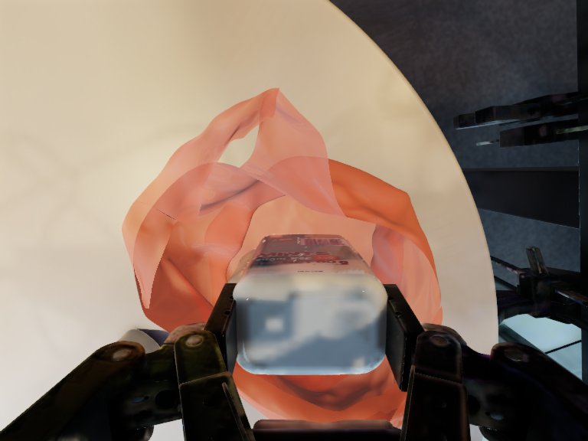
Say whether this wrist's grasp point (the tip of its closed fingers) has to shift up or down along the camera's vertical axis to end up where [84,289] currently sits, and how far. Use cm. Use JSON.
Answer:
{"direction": "down", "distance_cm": 3.7}

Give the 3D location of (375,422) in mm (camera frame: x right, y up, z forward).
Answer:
(18, -44, 76)

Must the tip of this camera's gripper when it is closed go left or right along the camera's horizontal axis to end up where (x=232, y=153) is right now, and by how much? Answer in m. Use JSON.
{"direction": "left", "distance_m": 0.066}

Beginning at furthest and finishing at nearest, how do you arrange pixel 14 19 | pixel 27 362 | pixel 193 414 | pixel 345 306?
pixel 27 362 > pixel 14 19 > pixel 345 306 > pixel 193 414

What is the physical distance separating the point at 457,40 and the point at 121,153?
4.588 feet

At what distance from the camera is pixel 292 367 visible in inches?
5.09

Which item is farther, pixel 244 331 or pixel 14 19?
pixel 14 19

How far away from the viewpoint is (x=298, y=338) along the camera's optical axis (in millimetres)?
128

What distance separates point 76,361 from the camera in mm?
372

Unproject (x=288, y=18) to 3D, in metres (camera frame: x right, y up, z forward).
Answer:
(-0.005, 0.182, 0.316)

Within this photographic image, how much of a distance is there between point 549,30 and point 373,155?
147.2cm

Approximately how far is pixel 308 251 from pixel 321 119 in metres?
0.20

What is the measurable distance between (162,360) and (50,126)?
12.96 inches

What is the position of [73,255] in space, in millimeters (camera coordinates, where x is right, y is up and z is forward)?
(-223, -35, 353)

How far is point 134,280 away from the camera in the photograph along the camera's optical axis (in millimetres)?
357

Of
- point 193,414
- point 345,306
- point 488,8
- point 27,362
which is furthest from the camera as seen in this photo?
point 488,8

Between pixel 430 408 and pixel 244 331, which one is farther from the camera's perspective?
pixel 244 331

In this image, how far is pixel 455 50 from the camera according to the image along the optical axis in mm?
1324

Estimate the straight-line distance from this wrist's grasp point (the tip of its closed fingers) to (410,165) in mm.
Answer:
233

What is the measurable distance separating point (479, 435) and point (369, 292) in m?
0.38

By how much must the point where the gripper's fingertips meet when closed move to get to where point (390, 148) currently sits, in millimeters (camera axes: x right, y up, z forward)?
(86, 104, 185)

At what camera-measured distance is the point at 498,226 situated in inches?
55.89

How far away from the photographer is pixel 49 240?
350mm

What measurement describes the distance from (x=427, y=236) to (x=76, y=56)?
1.228 feet

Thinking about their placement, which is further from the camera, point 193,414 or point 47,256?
point 47,256

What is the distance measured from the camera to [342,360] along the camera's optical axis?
0.13 m

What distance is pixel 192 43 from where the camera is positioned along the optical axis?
32.0 centimetres
